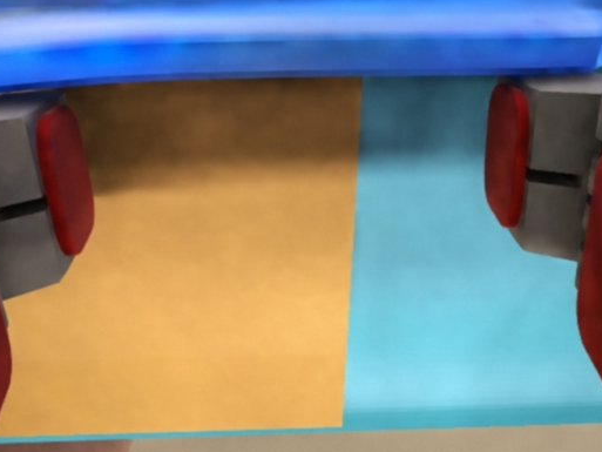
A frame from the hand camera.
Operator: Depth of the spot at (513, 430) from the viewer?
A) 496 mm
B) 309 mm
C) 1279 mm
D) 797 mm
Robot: C
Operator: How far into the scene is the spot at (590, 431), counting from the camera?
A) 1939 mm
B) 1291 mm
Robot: B
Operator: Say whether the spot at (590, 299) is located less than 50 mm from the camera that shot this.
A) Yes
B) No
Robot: B
